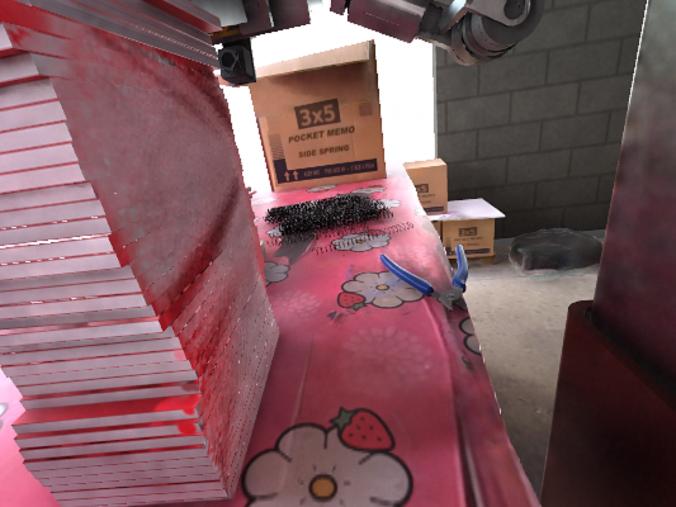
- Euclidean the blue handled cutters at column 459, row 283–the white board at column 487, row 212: 181.6 cm
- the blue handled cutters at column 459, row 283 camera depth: 28.8 cm
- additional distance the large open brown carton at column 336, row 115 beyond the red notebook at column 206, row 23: 61.2 cm
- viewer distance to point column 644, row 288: 16.1 cm
